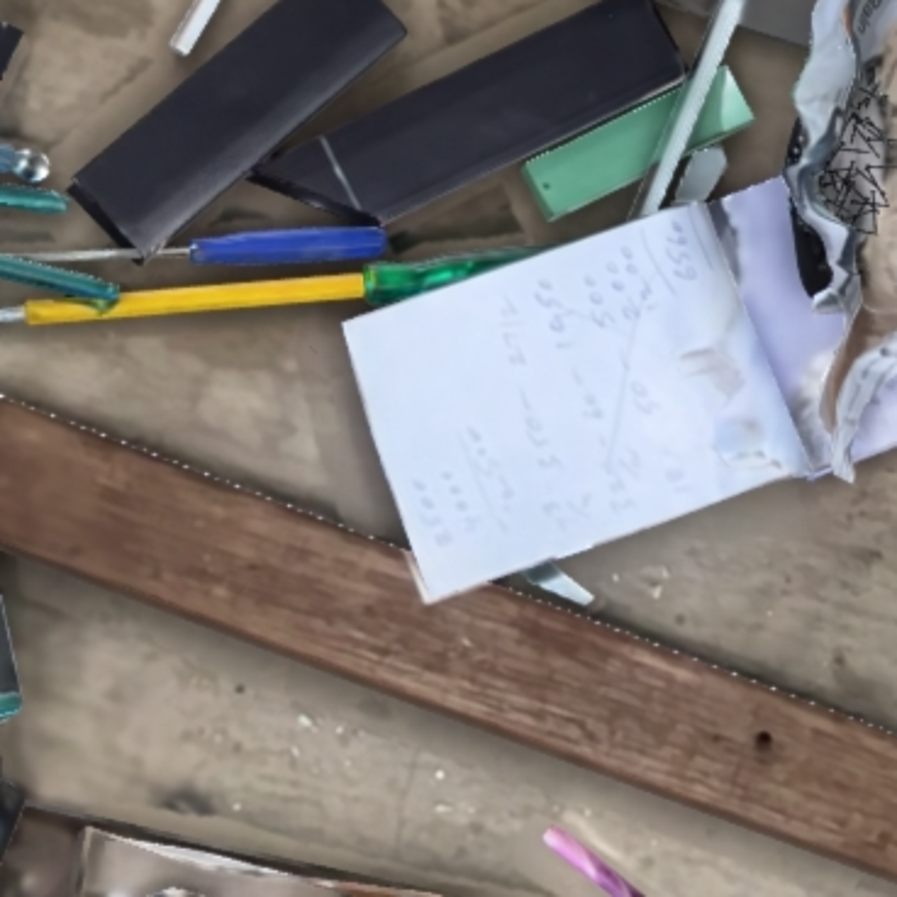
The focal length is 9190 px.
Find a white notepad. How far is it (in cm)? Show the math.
Position in the image: (571, 364)
Edge pixels: (565, 241), (654, 526)
Size in the image = sqrt((654 - 565)^2 + (526 - 241)^2) = 299 px
True size ≈ 10.8 cm
Depth = focal length * true size / size in the image = 9190 * 10.8 / 299 = 331.9 cm
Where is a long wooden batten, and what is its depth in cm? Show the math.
Position in the image: (279, 605)
Edge pixels: (506, 738), (555, 607)
Size in the image = sqrt((555 - 506)^2 + (738 - 607)^2) = 140 px
True size ≈ 5.0 cm
Depth = focal length * true size / size in the image = 9190 * 5.0 / 140 = 328.2 cm
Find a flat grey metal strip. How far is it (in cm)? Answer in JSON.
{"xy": [781, 3], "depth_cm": 335.8}
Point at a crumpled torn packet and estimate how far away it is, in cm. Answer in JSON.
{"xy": [883, 201], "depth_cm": 332.0}
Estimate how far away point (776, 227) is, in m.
3.322
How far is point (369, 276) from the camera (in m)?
3.276
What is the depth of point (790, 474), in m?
3.280
